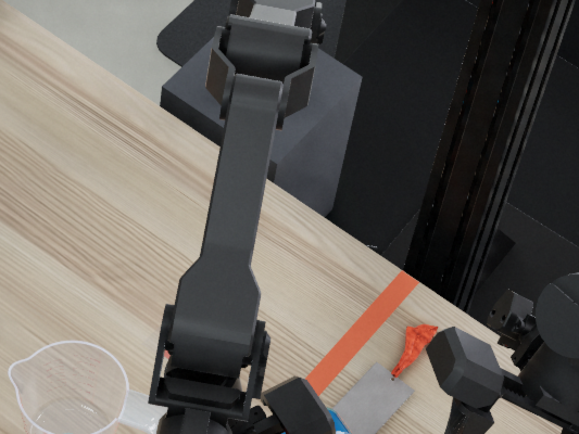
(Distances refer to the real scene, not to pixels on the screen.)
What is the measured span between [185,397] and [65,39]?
4.953ft

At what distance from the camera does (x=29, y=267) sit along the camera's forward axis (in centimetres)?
193.6

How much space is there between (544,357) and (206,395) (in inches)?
9.89

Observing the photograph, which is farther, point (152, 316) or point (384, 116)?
point (384, 116)

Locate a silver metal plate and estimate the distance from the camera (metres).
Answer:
[355, 408], 1.887 metres

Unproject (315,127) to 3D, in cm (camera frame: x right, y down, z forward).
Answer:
(2.5, -8.6, 207.0)

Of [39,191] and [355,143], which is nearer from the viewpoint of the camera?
[39,191]

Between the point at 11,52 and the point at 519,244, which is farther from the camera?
the point at 519,244

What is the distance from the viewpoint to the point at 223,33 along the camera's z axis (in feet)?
5.59

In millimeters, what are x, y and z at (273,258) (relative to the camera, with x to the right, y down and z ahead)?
(-15, 38, 1970)

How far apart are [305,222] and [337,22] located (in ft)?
3.73

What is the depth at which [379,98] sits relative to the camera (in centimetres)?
238.9

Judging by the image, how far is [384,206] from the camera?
230.6 cm

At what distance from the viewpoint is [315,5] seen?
201.9 centimetres

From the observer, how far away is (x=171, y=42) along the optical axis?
3.04 meters

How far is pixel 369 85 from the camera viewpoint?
2.40m

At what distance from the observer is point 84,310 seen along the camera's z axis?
6.287 feet

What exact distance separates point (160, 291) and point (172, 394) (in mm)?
358
